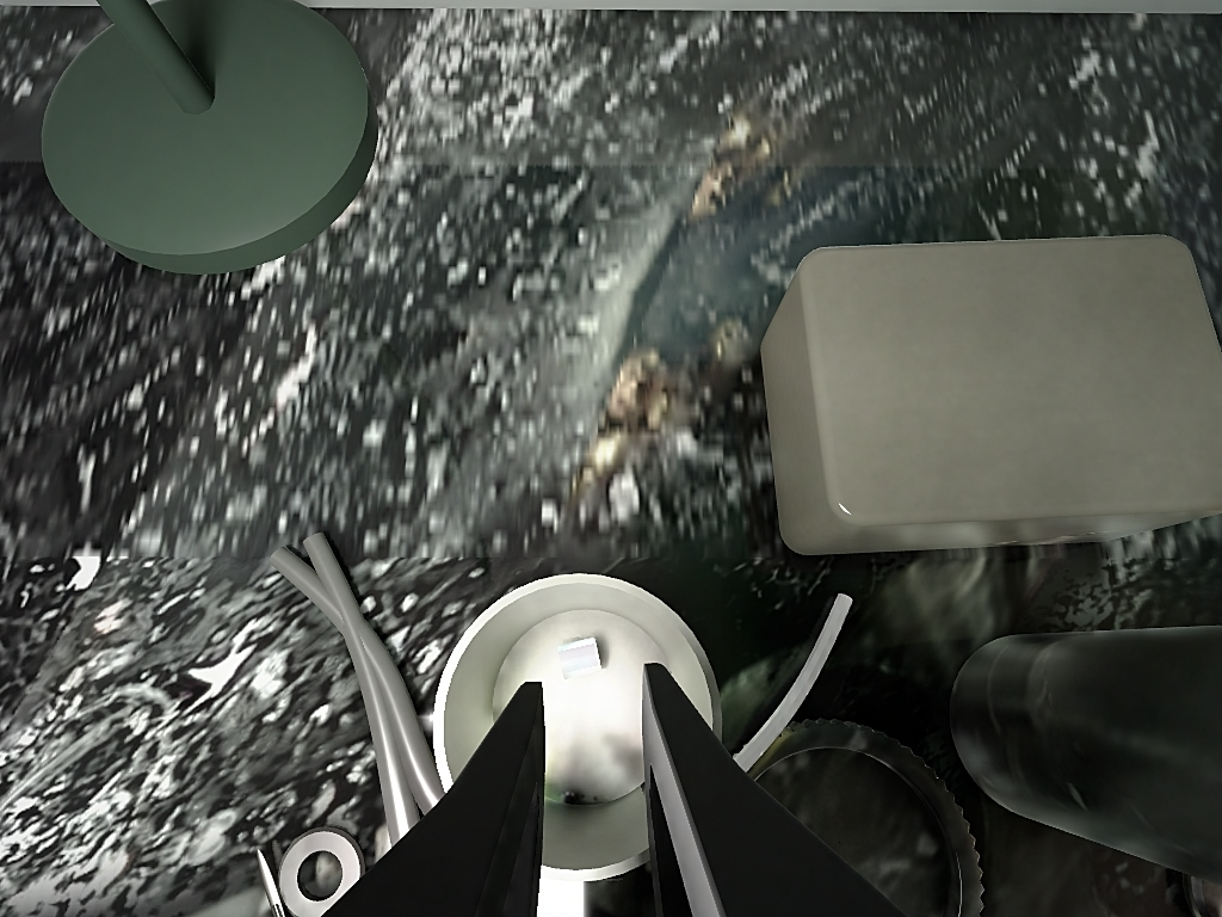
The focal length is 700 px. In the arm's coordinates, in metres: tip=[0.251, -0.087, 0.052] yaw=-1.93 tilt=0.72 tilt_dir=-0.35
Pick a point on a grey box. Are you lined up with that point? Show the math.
Grey box: at (890, 377)
Going straight down, the gripper lands at: (598, 684)
Error right in the picture ≈ 0.075 m
Error up in the picture ≈ 0.072 m
Picture right, in the arm's axes = (cos(yaw), sin(yaw)) = (cos(-1.93), sin(-1.93)) = (-0.352, -0.936)
Picture up, in the arm's axes = (-sin(yaw), cos(yaw)) = (0.936, -0.352)
Move = error right × picture right + error up × picture up = 0.075 × (-0.352, -0.936) + 0.072 × (0.936, -0.352) = (0.041, -0.096) m
Goal = tip + move = (0.251, -0.087) + (0.041, -0.096) = (0.292, -0.183) m
Distance to move = √(0.041² + (-0.096)²) = 0.104 m
Lined up (within 0.02 m)? 0.104 ≥ 0.02, so no
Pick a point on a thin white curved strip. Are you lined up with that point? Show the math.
Thin white curved strip: at (766, 736)
Going straight down, the gripper lands at: (598, 684)
Error right in the picture ≈ 0.045 m
Error up in the picture ≈ -0.014 m
Picture right, in the arm's axes = (cos(yaw), sin(yaw)) = (cos(-1.93), sin(-1.93)) = (-0.352, -0.936)
Picture up, in the arm's axes = (-sin(yaw), cos(yaw)) = (0.936, -0.352)
Move = error right × picture right + error up × picture up = 0.045 × (-0.352, -0.936) + (-0.014) × (0.936, -0.352) = (-0.029, -0.037) m
Goal = tip + move = (0.251, -0.087) + (-0.029, -0.037) = (0.222, -0.124) m
Distance to move = √((-0.029)² + (-0.037)²) = 0.047 m
Lined up (within 0.02 m)? 0.047 ≥ 0.02, so no
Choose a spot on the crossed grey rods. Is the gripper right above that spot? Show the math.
Crossed grey rods: at (383, 701)
Going straight down, the gripper lands at: (598, 684)
Error right in the picture ≈ -0.058 m
Error up in the picture ≈ -0.004 m
Picture right, in the arm's axes = (cos(yaw), sin(yaw)) = (cos(-1.93), sin(-1.93)) = (-0.352, -0.936)
Picture up, in the arm's axes = (-sin(yaw), cos(yaw)) = (0.936, -0.352)
Move = error right × picture right + error up × picture up = -0.058 × (-0.352, -0.936) + (-0.004) × (0.936, -0.352) = (0.017, 0.056) m
Goal = tip + move = (0.251, -0.087) + (0.017, 0.056) = (0.268, -0.031) m
Distance to move = √(0.017² + 0.056²) = 0.059 m
Lined up (within 0.02 m)? 0.059 ≥ 0.02, so no
